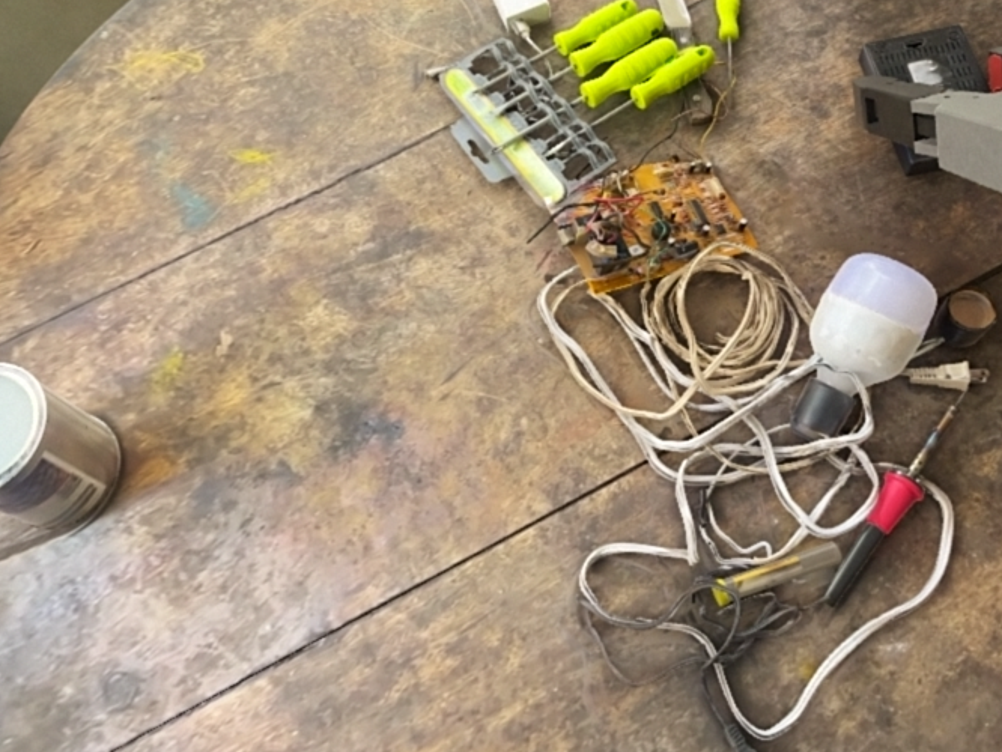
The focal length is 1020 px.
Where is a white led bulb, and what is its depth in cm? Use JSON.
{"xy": [850, 312], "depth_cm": 79.5}
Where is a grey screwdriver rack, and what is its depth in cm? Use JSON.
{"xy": [491, 130], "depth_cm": 96.9}
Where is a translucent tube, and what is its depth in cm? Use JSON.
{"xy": [753, 582], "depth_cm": 78.3}
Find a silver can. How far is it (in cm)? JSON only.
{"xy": [74, 453], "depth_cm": 81.3}
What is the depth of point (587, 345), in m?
0.890
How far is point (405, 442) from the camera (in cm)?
86.9
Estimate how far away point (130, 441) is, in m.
0.894
